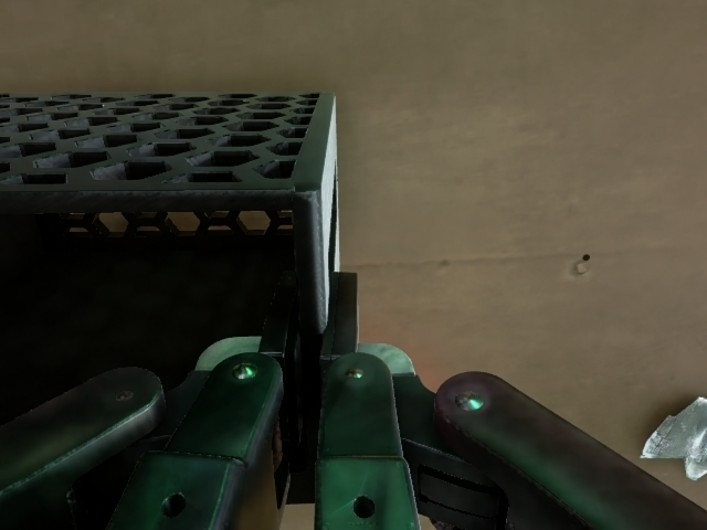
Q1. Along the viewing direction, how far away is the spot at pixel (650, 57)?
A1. 21 cm

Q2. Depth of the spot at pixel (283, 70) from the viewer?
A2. 22 cm

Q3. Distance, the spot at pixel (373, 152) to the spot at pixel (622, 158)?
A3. 12 cm

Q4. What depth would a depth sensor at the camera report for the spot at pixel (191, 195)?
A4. 9 cm

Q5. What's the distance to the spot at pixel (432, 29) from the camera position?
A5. 21 cm

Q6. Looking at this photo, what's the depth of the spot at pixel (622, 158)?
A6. 23 cm

